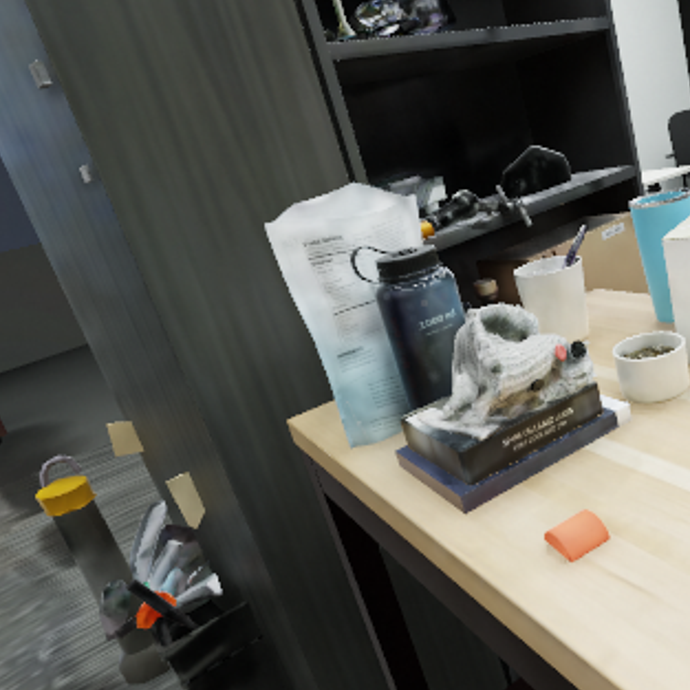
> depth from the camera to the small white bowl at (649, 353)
68.2 centimeters
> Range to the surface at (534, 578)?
47.5 centimeters
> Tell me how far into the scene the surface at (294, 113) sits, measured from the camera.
119.5 centimeters
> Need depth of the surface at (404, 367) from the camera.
75.6 centimeters
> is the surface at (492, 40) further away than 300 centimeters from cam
no
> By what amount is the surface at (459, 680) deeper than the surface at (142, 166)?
36.6 centimeters
